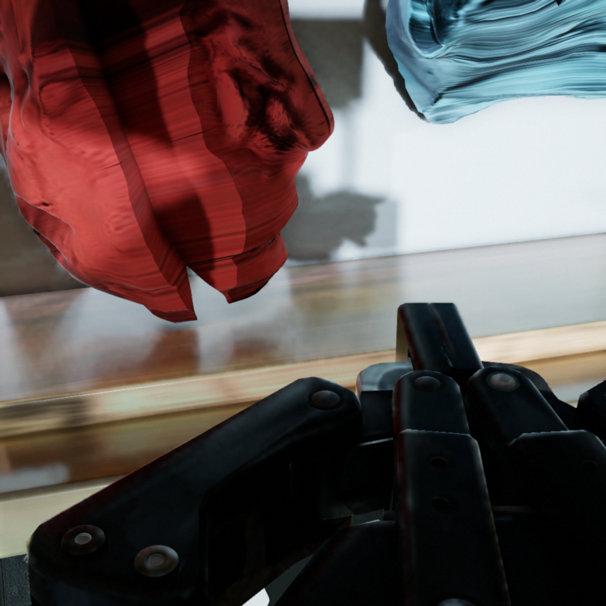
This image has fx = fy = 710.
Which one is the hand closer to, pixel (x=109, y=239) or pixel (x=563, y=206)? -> pixel (x=109, y=239)
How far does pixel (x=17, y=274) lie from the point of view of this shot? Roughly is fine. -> ~35 cm
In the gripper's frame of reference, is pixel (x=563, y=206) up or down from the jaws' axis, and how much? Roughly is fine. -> down: 4 cm
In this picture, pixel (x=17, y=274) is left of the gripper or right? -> left
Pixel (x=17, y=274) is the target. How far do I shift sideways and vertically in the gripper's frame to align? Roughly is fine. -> left: 17 cm and down: 6 cm
